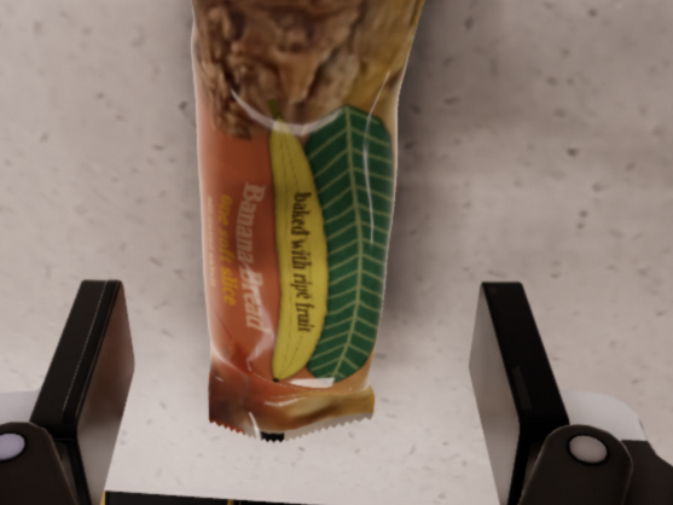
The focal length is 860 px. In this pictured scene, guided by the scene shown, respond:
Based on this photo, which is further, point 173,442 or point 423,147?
point 173,442

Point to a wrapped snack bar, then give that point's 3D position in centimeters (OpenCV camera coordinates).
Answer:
(320, 135), at (-0.3, -2.2, 16.2)

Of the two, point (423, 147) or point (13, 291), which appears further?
point (13, 291)

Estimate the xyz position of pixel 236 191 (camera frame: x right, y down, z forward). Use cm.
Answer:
(-2.0, -1.2, 17.0)

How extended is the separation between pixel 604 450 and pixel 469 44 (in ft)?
0.315

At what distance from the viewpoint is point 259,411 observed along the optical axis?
0.217 m

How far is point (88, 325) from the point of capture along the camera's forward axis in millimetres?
141

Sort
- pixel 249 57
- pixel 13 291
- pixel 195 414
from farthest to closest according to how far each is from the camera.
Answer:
pixel 195 414 > pixel 13 291 > pixel 249 57

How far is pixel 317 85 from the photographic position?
15.8 cm

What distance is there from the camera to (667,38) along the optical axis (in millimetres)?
181

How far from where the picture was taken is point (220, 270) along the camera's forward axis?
0.605 ft

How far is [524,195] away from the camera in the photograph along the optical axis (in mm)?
202

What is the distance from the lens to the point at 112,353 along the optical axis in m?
0.145

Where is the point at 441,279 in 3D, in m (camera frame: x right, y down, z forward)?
(0.026, 0.007, 0.216)

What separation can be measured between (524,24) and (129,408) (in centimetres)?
14.5

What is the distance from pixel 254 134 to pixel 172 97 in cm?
3.3

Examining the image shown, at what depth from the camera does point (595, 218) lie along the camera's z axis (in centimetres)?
20.6

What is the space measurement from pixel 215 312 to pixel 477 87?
7.7 centimetres
